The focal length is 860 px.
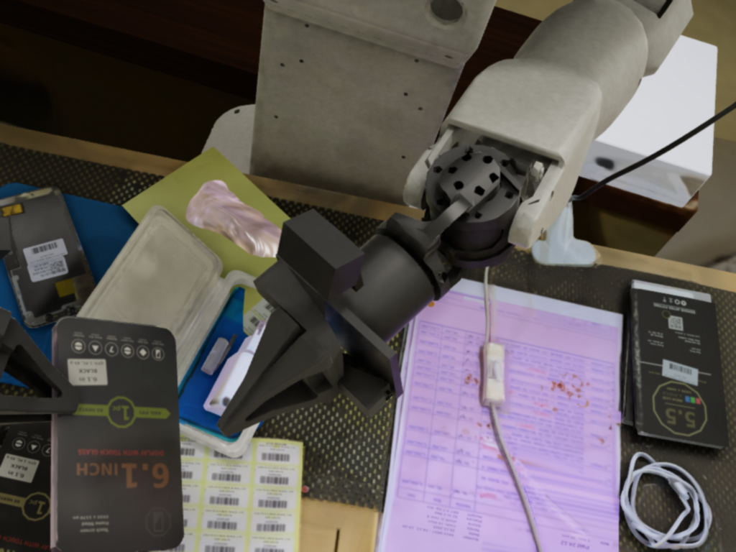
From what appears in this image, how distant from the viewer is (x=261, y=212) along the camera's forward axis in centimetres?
87.2

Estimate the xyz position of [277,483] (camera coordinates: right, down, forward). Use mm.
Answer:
(-79, 181, 752)

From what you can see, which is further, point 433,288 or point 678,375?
point 678,375

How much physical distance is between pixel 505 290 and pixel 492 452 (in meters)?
0.175

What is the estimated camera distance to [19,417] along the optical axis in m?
0.595

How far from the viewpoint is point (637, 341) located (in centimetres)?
86.7

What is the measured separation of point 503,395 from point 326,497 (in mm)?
191

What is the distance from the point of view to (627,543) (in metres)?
0.783

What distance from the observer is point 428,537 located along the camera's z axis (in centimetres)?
75.1

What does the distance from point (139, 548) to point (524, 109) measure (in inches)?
16.21

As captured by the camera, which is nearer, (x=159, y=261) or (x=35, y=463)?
(x=35, y=463)

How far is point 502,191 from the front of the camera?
55.1 cm

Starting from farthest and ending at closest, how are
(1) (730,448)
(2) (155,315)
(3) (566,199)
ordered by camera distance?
(1) (730,448) > (2) (155,315) > (3) (566,199)

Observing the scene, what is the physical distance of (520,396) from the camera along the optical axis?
2.726ft

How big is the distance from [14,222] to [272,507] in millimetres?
368

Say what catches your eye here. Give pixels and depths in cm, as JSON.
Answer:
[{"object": "coiled white cable", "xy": [654, 468], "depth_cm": 81.2}, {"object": "black box", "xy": [680, 403], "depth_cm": 84.1}, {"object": "crumpled plastic wrapper", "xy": [228, 213], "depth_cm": 85.1}, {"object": "white cord switch", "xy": [489, 388], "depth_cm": 81.5}, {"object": "stained paper forms", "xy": [586, 425], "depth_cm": 82.9}]

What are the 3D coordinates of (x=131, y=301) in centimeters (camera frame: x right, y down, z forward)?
(-20.9, 2.2, 76.0)

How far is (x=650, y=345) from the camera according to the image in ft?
2.846
